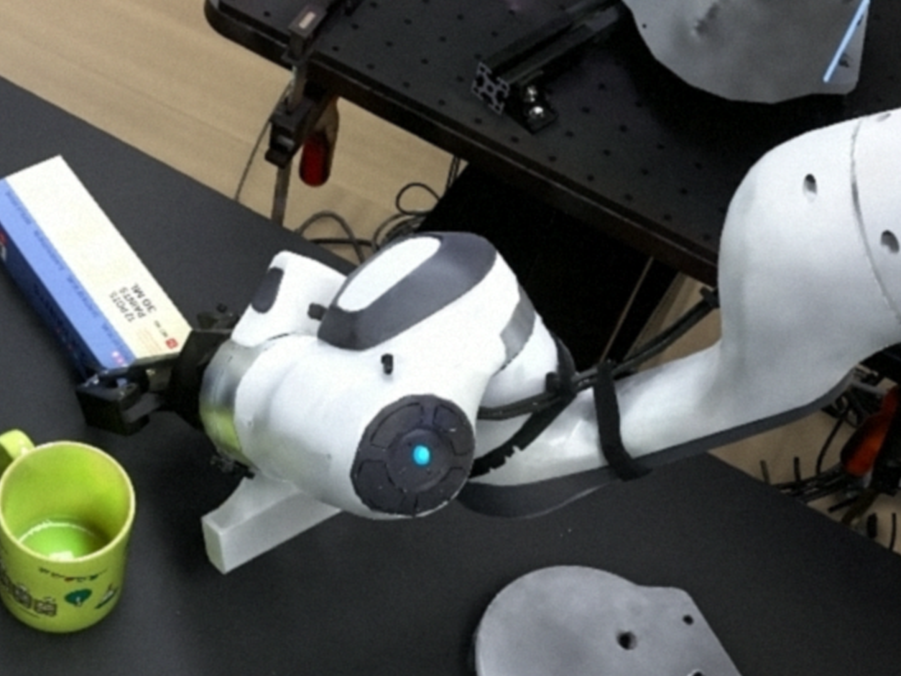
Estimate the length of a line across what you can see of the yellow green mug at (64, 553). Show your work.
Actual size ≈ 12.4 cm
Opposite edges: (62, 441), (67, 631)
Size in pixels = √((67 - 62)² + (631 - 441)²) = 190 px
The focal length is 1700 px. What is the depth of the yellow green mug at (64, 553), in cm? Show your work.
Depth = focal length · actual size / size in pixels = 1700 · 12.4 / 190 = 110.9 cm
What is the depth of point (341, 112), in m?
2.474
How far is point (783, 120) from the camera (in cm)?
126.4
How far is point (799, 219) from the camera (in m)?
0.802
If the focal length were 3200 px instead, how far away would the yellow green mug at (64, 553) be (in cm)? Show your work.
Depth = focal length · actual size / size in pixels = 3200 · 12.4 / 190 = 208.8 cm
